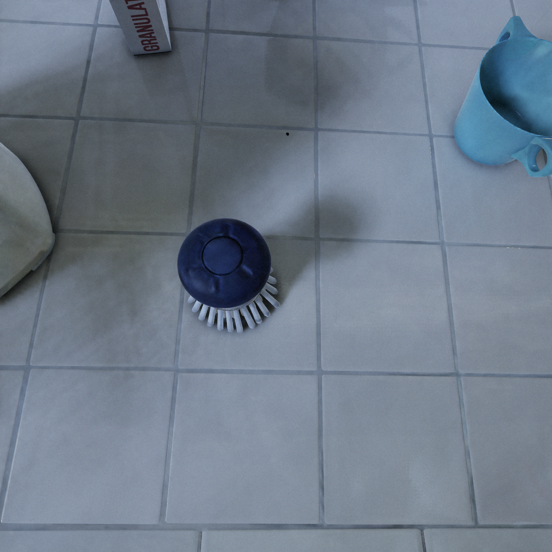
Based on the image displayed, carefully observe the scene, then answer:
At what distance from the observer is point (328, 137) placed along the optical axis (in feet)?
1.043

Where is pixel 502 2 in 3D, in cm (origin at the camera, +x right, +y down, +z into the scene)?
(25.3, -30.6, 37.3)

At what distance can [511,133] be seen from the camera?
0.858 feet

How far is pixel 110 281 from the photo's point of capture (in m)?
0.273

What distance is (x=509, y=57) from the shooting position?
0.290 meters

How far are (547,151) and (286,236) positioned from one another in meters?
0.210

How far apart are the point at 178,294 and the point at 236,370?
7.8 cm

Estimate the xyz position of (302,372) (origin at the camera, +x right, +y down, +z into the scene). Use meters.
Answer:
(0.021, 0.076, 0.263)

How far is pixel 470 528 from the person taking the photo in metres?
0.241

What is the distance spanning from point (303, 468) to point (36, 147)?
1.157 ft

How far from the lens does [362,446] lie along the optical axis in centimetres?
25.1

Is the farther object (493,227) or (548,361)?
(493,227)

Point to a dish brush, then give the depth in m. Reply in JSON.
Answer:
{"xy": [252, 307], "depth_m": 0.249}

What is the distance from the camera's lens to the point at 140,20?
299 mm

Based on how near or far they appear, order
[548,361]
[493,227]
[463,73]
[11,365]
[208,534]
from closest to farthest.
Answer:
[208,534] → [11,365] → [548,361] → [493,227] → [463,73]

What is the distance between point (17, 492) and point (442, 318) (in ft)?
1.123

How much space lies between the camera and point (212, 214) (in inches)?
11.50

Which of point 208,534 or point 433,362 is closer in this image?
point 208,534
